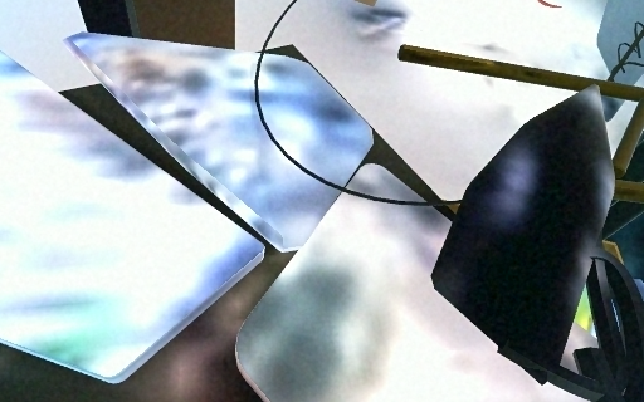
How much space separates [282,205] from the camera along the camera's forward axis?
4.42 inches

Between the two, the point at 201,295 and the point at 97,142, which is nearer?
the point at 201,295

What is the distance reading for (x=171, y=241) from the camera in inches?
4.17

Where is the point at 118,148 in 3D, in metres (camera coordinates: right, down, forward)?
(-0.065, -0.017, 0.122)

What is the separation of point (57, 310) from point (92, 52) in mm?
97

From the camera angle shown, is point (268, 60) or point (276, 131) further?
point (268, 60)

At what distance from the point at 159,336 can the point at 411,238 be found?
3.03 inches

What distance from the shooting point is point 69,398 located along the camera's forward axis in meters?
0.09

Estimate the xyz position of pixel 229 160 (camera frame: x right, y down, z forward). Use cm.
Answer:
(-2.9, -1.3, 11.8)

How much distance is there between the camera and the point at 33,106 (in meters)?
0.12

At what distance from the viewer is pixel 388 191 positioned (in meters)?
0.13

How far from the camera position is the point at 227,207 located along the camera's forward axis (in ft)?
0.41

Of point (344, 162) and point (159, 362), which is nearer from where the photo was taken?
point (159, 362)

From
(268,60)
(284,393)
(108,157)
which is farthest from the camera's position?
(268,60)

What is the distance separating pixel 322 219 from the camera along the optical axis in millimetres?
120

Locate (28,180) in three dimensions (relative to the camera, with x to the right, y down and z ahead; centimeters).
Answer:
(-8.4, -0.6, 10.9)

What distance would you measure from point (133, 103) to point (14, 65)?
4.7 centimetres

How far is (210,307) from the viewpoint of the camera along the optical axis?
10.5cm

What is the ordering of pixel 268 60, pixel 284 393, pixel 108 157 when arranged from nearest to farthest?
pixel 284 393 → pixel 108 157 → pixel 268 60

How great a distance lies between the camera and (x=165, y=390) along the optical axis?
9.1 cm

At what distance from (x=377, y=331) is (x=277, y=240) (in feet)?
0.12

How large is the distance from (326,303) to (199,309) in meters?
0.03

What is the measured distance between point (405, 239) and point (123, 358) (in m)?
0.08
